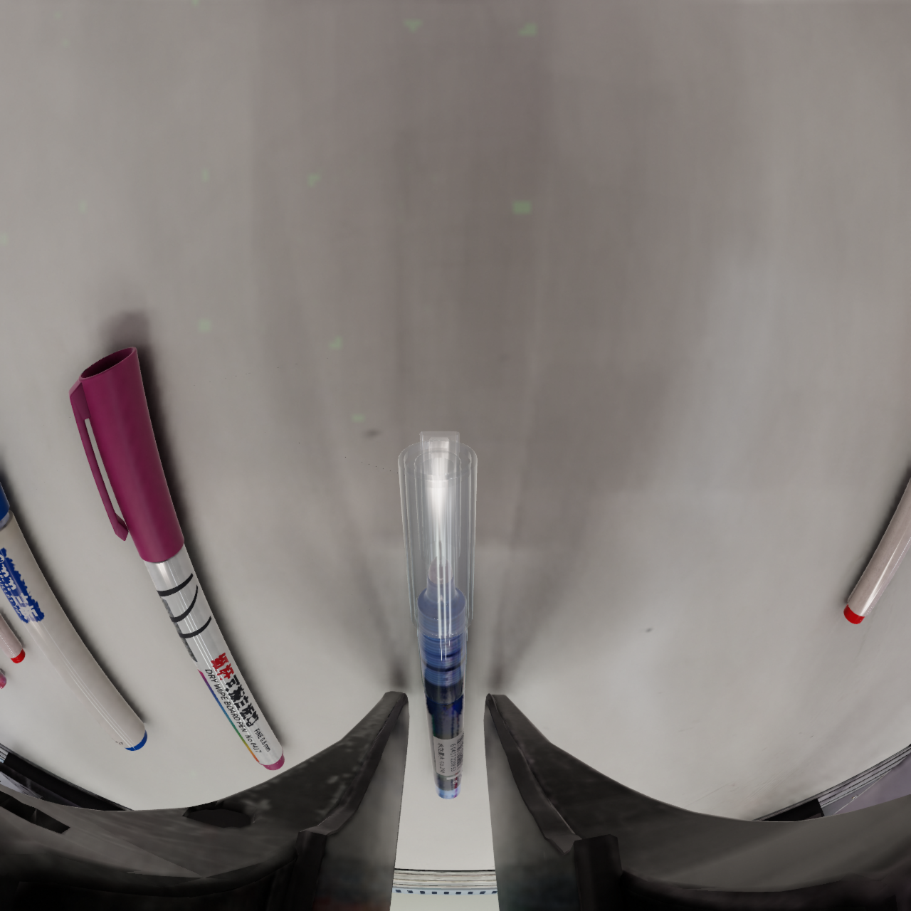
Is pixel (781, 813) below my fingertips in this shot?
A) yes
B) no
A)
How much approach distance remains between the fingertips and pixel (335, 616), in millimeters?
6 mm
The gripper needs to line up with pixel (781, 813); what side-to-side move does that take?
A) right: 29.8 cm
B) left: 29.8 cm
A)
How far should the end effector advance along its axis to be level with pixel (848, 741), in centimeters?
1.0 cm
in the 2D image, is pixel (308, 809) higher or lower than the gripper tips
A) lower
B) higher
A)
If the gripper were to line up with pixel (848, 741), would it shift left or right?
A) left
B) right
B)
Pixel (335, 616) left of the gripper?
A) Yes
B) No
A)
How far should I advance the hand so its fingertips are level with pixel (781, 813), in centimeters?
1.2 cm
